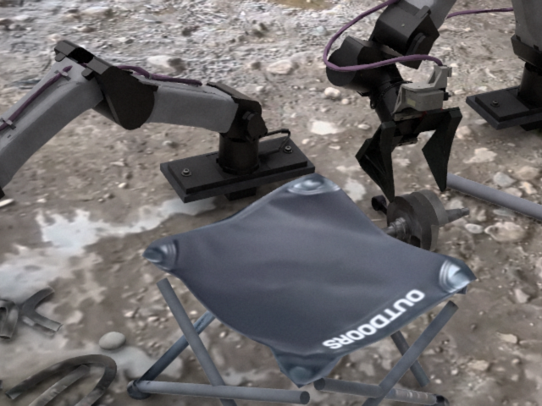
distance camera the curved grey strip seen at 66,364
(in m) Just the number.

1.60

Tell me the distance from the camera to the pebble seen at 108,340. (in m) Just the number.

1.64

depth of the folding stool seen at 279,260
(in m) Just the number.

1.51

